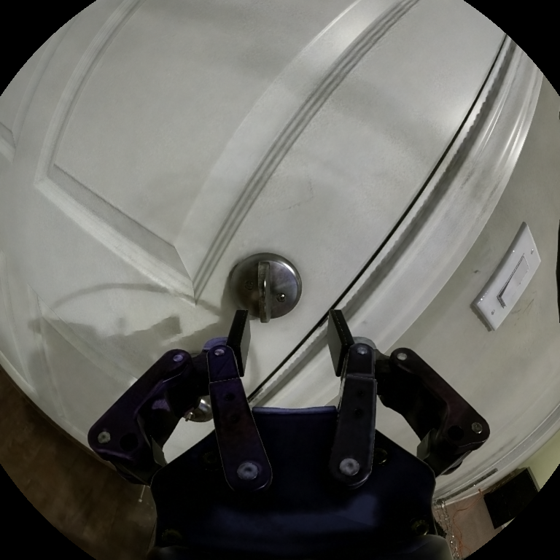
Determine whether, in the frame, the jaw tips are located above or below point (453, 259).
In the frame, the jaw tips are below point (453, 259).

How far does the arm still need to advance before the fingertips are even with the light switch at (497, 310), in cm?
The light switch at (497, 310): 4cm.

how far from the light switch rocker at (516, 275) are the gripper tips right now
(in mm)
The gap is 281mm.

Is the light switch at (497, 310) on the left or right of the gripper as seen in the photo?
Right for the light switch at (497, 310).

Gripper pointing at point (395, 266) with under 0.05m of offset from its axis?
No.

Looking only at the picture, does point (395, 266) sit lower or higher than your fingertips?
In the picture, point (395, 266) appears higher than the fingertips.

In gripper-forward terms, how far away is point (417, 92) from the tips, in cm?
6cm.

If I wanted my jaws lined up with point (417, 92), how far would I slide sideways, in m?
Looks like 0.12m to the right.

